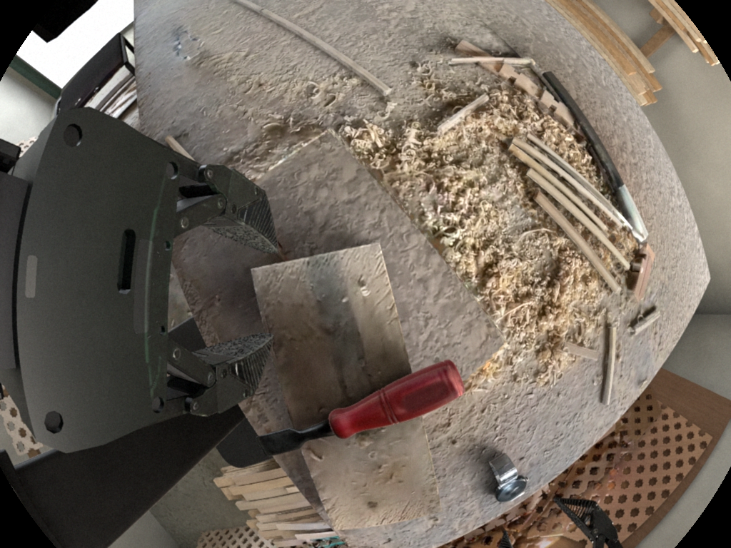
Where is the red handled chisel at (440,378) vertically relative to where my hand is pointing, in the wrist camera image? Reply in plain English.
A correction of 6.8 cm down.

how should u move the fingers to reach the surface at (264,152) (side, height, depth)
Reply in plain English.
It's 5.4 cm left, 15.8 cm up and 6.8 cm forward.

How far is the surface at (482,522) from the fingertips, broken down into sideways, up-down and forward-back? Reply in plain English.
Go 21.2 cm right, 30.8 cm down and 10.5 cm forward.

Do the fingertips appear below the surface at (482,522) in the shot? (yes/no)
No.

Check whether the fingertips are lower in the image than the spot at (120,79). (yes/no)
Yes.

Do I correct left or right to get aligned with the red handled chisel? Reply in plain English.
That's right.

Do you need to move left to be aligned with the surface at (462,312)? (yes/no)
no

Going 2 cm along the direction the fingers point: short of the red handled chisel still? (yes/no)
yes

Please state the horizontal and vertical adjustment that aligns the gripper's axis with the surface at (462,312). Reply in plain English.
The alignment correction needed for the surface at (462,312) in the gripper's own frame is 15.6 cm right and 1.8 cm down.

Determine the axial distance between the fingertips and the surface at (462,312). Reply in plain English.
About 9.5 cm, forward only.

